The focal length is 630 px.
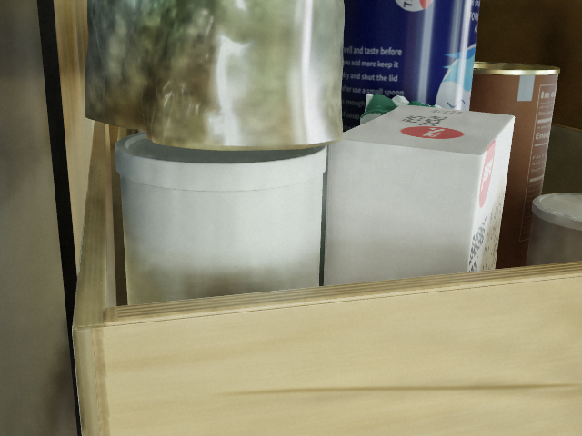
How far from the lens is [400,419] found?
17.5cm

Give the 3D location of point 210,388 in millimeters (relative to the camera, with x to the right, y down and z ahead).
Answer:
(-20, 42, 156)

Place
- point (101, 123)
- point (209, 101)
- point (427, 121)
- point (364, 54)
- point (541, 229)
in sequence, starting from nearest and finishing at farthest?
point (209, 101) < point (427, 121) < point (364, 54) < point (541, 229) < point (101, 123)

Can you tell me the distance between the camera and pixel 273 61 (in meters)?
0.165

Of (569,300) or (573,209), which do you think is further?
(573,209)

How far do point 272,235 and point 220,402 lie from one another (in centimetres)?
5.0

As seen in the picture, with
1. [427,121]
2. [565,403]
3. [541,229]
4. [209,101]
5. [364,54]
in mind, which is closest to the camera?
[209,101]

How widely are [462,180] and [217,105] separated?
8.2 cm

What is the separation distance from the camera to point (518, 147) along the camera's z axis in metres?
0.351

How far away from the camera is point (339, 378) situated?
165mm

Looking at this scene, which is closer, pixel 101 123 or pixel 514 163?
pixel 514 163

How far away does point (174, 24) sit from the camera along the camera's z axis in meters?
0.163

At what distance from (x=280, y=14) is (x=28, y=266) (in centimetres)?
13.5

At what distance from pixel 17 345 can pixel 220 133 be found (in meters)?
0.101

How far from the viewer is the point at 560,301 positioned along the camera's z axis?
0.585 ft

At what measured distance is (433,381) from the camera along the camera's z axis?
0.572ft

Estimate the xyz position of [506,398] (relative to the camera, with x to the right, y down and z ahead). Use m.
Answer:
(0.063, 0.053, 0.183)

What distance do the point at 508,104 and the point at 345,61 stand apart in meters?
0.100

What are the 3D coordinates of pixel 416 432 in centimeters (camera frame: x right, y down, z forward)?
(3.5, 6.1, 17.8)

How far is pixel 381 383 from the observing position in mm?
170

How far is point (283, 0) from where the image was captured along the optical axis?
160mm

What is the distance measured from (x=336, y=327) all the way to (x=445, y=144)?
0.253 feet

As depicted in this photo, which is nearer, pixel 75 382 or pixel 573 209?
pixel 573 209
